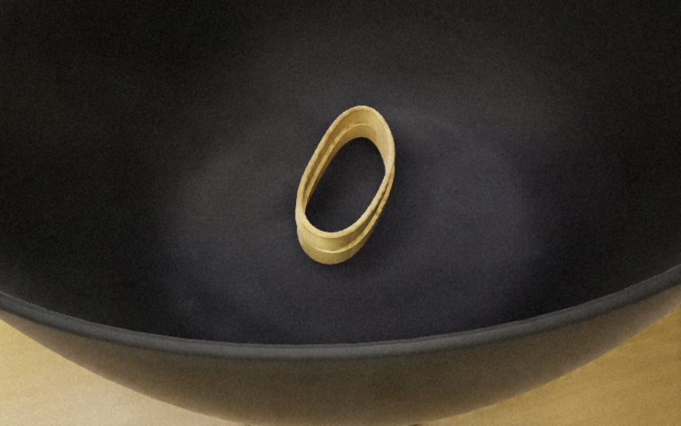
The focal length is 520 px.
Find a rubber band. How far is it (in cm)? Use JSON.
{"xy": [351, 236], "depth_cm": 13.1}
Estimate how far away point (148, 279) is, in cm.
12.5
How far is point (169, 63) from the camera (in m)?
0.17
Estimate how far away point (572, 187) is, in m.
0.14
